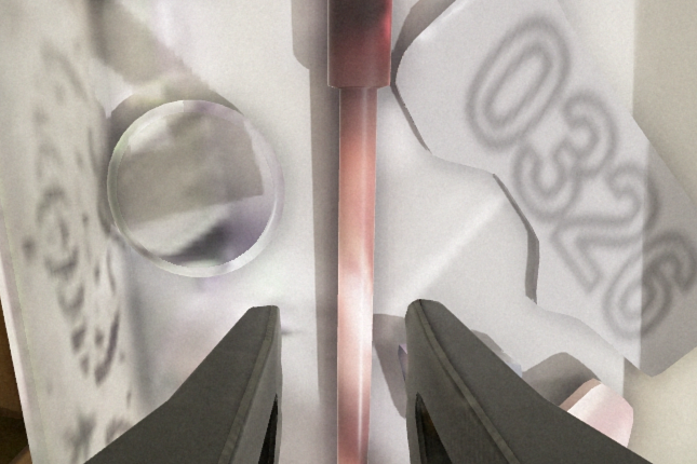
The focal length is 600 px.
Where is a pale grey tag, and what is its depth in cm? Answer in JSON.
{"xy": [634, 265], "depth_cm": 13.7}
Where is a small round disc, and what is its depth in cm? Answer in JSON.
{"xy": [185, 202], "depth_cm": 13.1}
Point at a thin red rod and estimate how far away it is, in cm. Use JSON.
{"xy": [347, 19], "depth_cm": 11.7}
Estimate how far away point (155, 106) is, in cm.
13.3
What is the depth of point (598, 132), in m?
0.130
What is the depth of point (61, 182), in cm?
11.2
